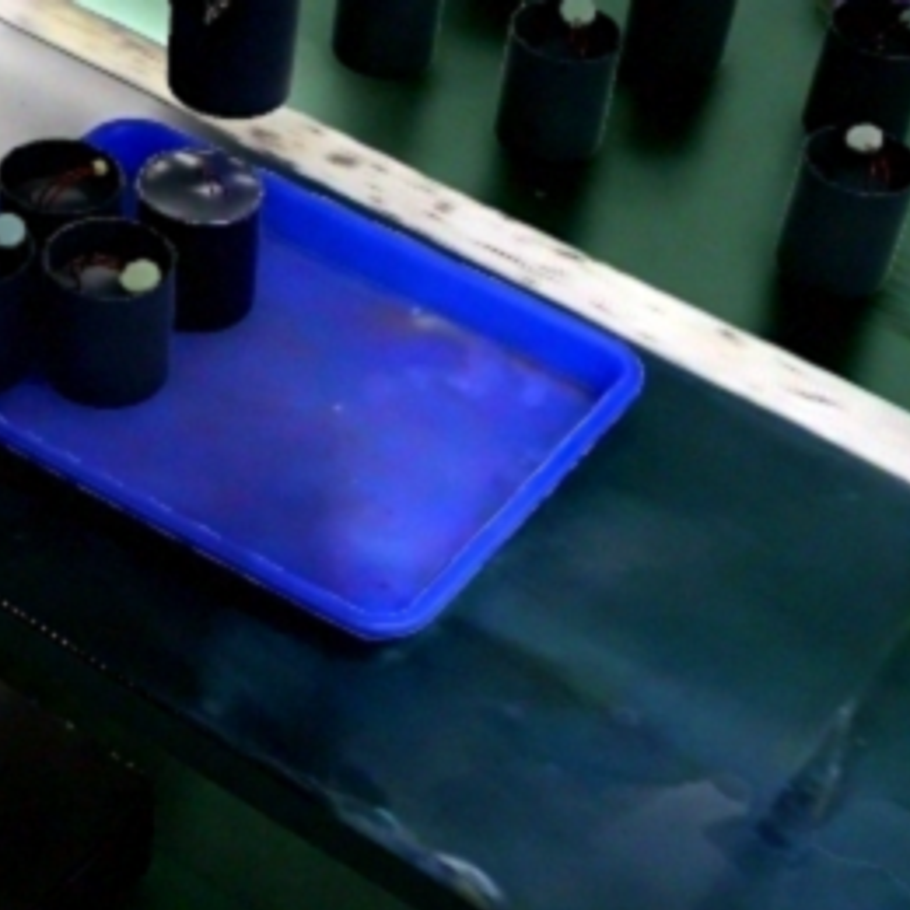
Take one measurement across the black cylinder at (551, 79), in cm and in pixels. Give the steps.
True size ≈ 6.2 cm
Edge pixels: (500, 71), (612, 90)
Size in pixels = √((612 - 500)² + (90 - 71)²) = 114 px
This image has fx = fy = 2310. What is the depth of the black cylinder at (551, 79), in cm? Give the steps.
Depth = focal length × true size / size in pixels = 2310 × 6.2 / 114 = 125.6 cm
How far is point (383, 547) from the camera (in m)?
1.059
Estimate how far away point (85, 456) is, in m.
1.085
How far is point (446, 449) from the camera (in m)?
1.109
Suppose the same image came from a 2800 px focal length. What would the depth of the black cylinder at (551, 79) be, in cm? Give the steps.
Depth = focal length × true size / size in pixels = 2800 × 6.2 / 114 = 152.3 cm
